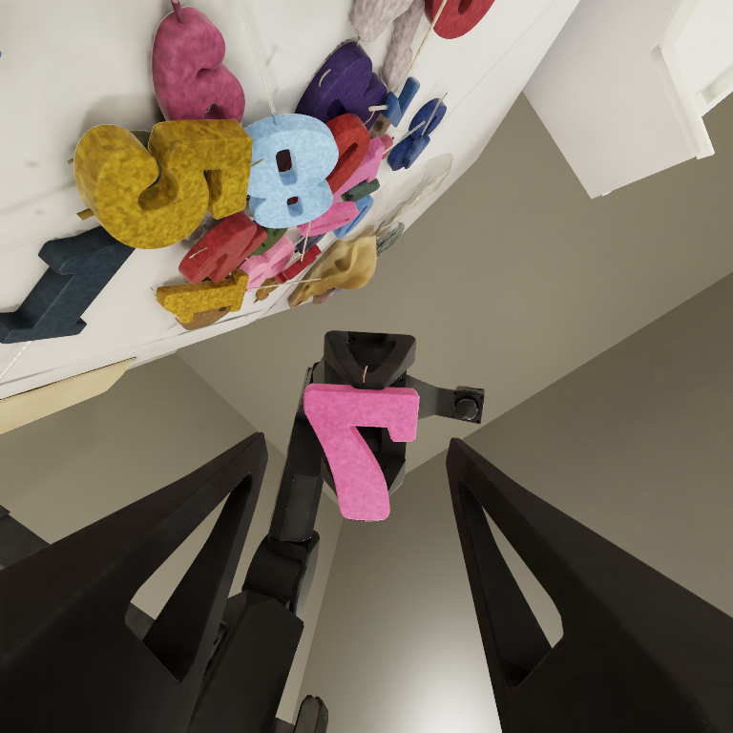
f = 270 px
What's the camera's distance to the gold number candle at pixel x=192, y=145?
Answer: Somewhere near 10.8 cm.
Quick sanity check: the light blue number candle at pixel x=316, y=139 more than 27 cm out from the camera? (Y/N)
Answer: N
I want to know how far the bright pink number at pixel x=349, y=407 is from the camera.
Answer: Estimated at 13.6 cm.
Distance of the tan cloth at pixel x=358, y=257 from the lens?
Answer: About 53.9 cm.
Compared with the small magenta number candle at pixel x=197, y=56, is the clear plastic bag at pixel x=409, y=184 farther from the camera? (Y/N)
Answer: Y
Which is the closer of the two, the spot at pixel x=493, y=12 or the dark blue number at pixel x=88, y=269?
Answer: It's the dark blue number at pixel x=88, y=269.
